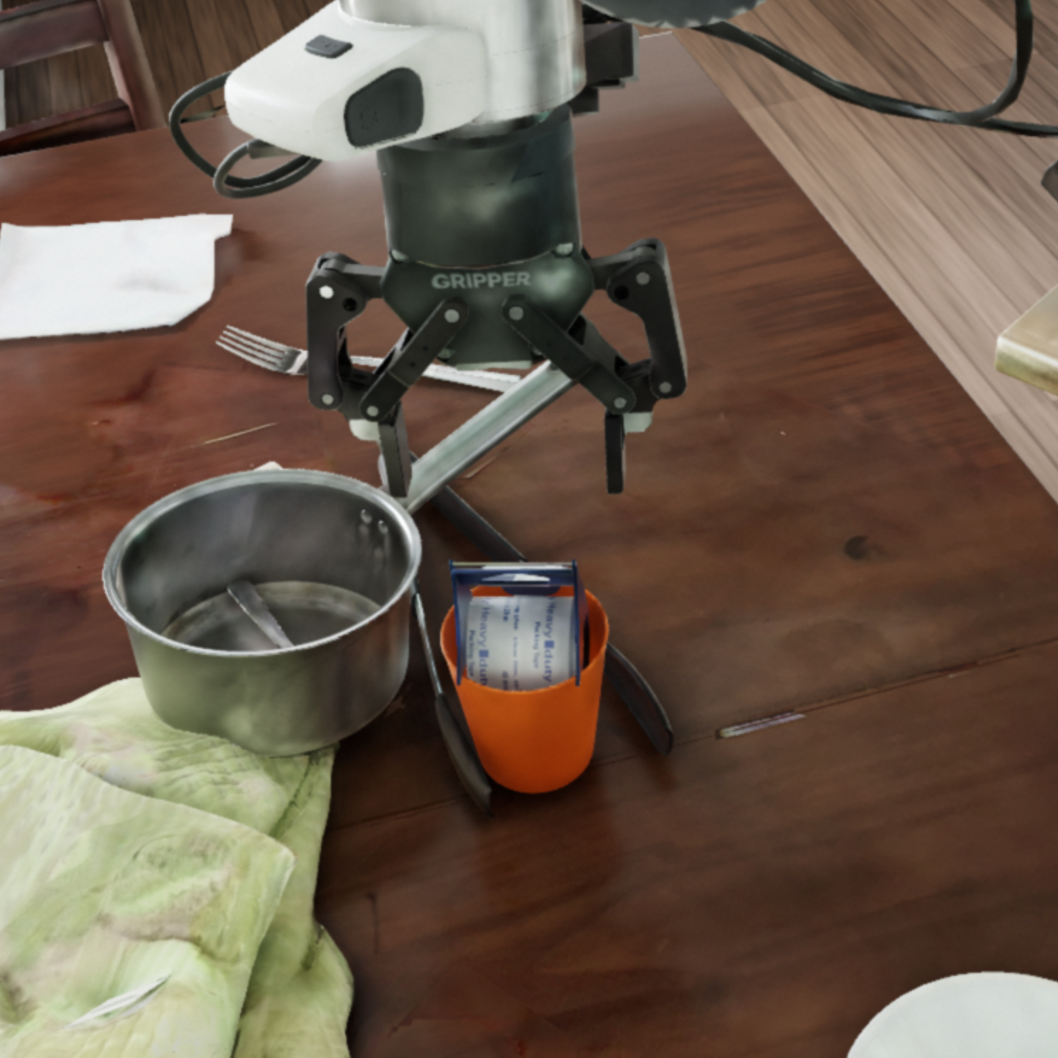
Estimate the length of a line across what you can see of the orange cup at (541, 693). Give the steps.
True size ≈ 6.4 cm
Endpoints: (461, 703), (600, 686)
Size in the image = √((600 - 461)² + (703 - 686)²) = 140 px
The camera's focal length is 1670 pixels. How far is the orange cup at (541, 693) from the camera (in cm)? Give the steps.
Distance from the camera = focal length · true size / size in the image = 1670 · 6.4 / 140 = 76.3 cm
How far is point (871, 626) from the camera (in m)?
0.87
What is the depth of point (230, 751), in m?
0.79
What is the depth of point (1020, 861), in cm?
75.3
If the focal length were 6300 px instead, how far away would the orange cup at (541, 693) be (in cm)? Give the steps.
Distance from the camera = focal length · true size / size in the image = 6300 · 6.4 / 140 = 288.0 cm
